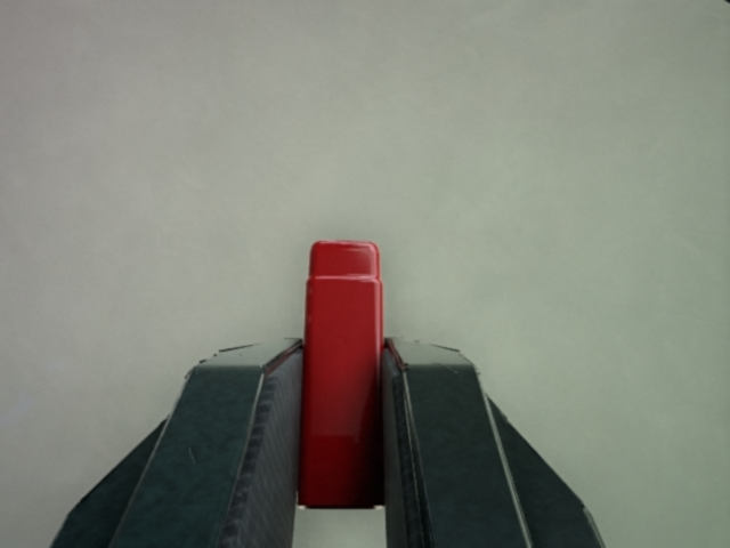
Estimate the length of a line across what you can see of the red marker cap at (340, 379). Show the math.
Physical size: about 3.5 cm
Opposite edges: (340, 241), (340, 508)
Size in pixels = 508 - 241 = 267 px
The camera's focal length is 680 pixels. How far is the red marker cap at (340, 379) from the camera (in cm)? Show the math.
Distance = focal length * physical size / size in pixels = 680 * 3.5 / 267 = 8.9 cm
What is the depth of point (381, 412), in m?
0.09
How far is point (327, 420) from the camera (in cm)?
8.4
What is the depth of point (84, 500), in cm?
5.8
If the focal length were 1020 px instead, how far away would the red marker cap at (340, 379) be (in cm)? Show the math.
Distance = focal length * physical size / size in pixels = 1020 * 3.5 / 267 = 13.4 cm
